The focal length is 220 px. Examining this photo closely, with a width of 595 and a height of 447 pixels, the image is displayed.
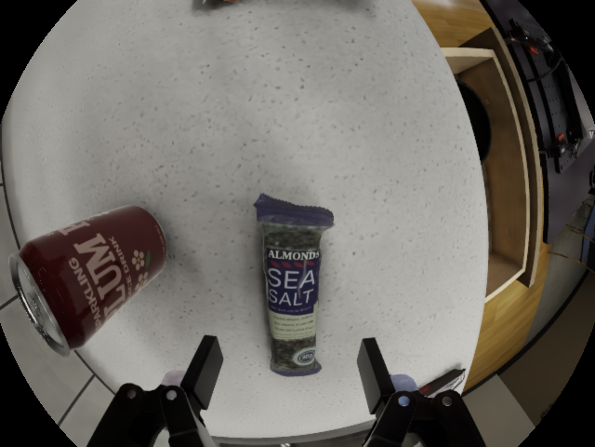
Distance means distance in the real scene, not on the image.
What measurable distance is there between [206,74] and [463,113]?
18.5 cm

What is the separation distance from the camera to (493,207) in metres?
0.279

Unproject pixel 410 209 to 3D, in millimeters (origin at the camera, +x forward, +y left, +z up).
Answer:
(133, -77, 10)

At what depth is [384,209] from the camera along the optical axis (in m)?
0.133

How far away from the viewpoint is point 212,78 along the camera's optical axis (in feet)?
0.362

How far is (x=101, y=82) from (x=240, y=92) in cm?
14.1

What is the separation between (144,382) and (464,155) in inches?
17.67

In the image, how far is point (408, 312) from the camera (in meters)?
0.155

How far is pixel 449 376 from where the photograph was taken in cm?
17.7

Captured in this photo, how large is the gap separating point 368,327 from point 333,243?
8.3 centimetres

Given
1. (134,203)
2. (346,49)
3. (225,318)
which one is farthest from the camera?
(225,318)

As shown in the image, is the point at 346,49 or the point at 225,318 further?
the point at 225,318

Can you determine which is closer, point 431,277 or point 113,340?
point 431,277

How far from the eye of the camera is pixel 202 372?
2.96 inches

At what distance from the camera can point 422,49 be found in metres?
0.102

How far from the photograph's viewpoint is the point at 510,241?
24.8cm

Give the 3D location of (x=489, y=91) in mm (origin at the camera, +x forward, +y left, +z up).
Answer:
(186, -285, 195)
